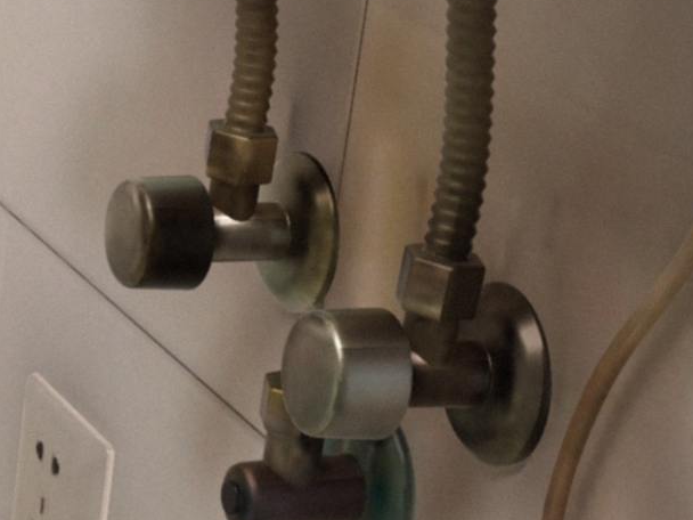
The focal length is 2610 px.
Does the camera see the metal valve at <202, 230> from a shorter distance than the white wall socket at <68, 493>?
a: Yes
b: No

a

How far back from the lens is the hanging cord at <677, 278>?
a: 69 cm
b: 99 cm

a

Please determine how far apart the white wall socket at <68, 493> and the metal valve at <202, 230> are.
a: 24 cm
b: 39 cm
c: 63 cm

a

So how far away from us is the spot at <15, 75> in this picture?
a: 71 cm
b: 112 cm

b

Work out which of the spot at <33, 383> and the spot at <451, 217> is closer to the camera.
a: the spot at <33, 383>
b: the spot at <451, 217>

b

